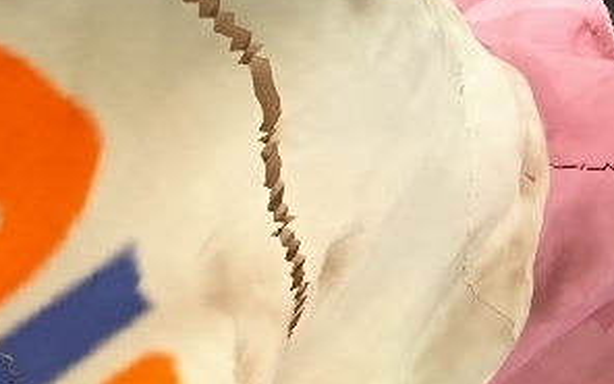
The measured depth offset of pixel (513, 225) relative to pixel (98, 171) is 0.071 m.
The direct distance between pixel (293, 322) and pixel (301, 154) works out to 0.033 m.
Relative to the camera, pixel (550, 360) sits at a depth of 0.253 m.
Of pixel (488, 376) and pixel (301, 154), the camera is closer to pixel (301, 154).
